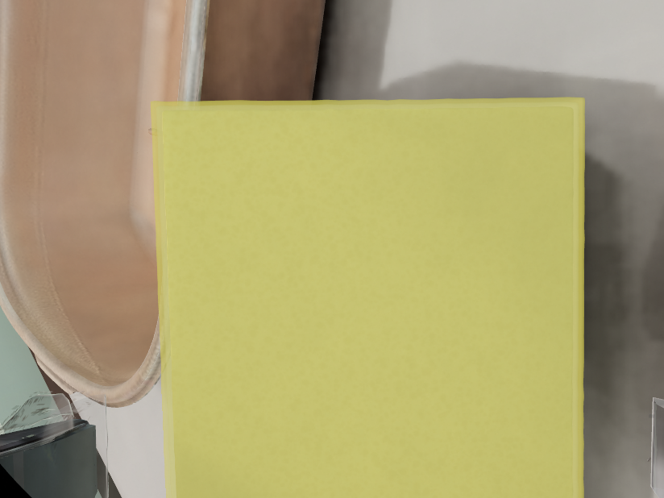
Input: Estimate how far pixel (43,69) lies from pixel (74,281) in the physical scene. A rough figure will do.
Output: about 6 centimetres
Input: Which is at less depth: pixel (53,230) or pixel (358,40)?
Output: pixel (358,40)
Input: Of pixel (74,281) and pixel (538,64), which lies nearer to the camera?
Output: pixel (538,64)
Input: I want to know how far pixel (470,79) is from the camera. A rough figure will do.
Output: about 17 centimetres
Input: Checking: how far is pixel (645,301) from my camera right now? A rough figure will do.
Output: about 14 centimetres
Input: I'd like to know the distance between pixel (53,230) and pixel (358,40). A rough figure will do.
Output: about 12 centimetres
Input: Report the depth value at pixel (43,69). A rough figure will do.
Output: about 24 centimetres
